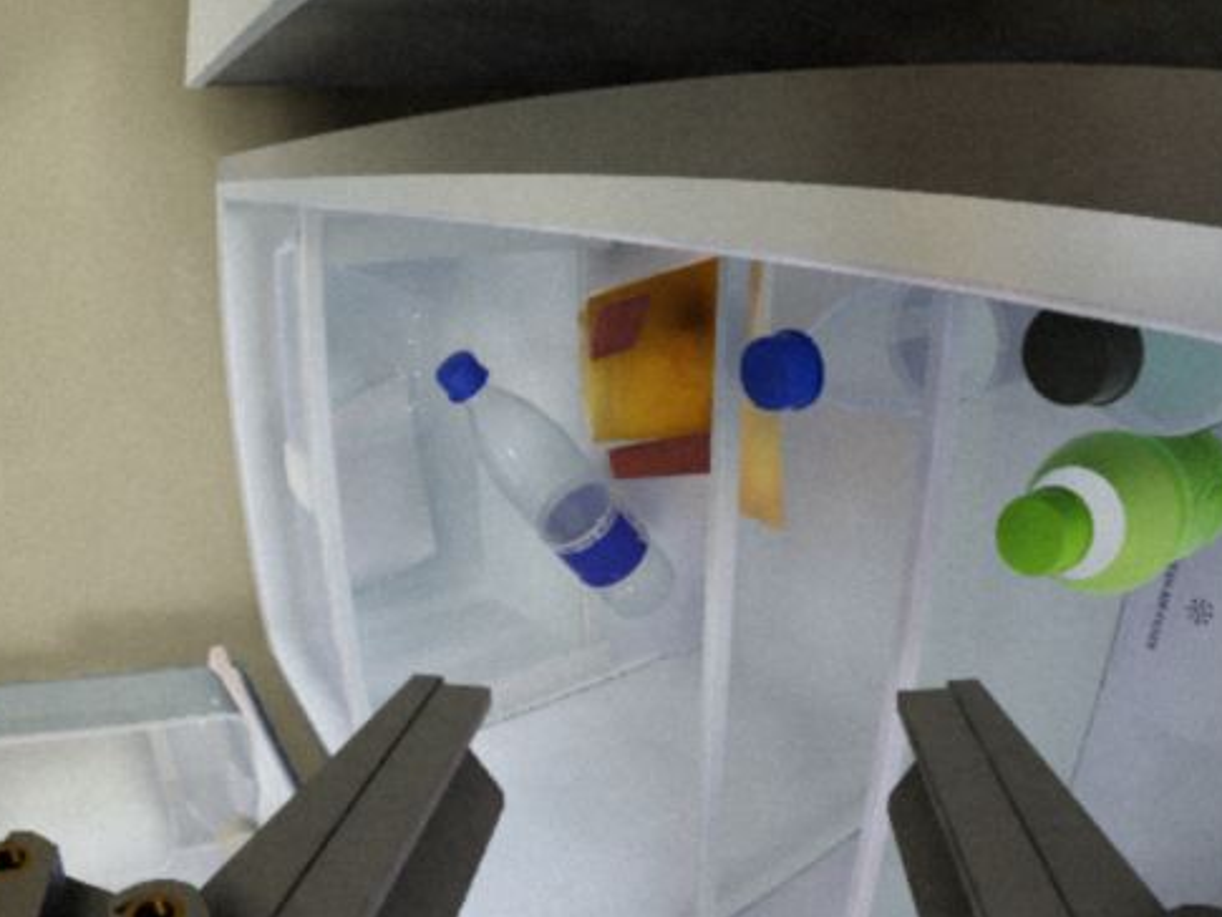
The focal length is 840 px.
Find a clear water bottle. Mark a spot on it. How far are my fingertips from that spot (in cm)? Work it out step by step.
Where the fingertips would meet: pixel (694, 739), depth ≈ 11.9 cm
Clear water bottle: pixel (507, 449), depth ≈ 58.8 cm
Forward = object depth - fingertip depth = 58.8 - 11.9 = 46.9 cm
Right of the fingertips ≈ -15.4 cm
Down from the fingertips ≈ -1.4 cm
Total distance = √(forward² + right² + down²) = √(46.9² + (-15.4)² + (-1.4)²) = 49.4 cm
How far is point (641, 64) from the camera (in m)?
0.640
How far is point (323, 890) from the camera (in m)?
0.065
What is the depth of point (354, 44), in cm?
49.5
